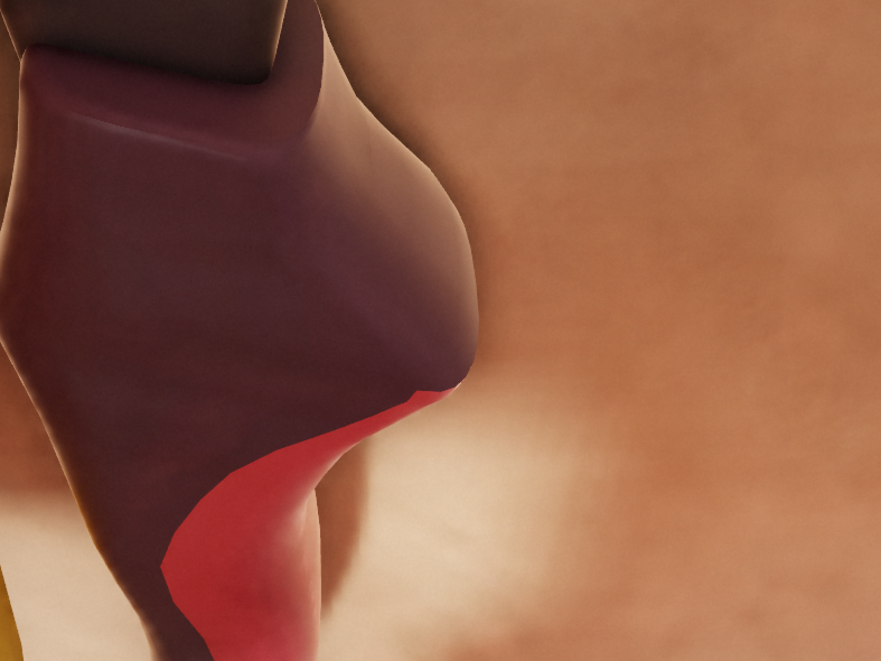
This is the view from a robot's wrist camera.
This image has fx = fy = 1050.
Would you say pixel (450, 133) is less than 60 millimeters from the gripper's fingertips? Yes
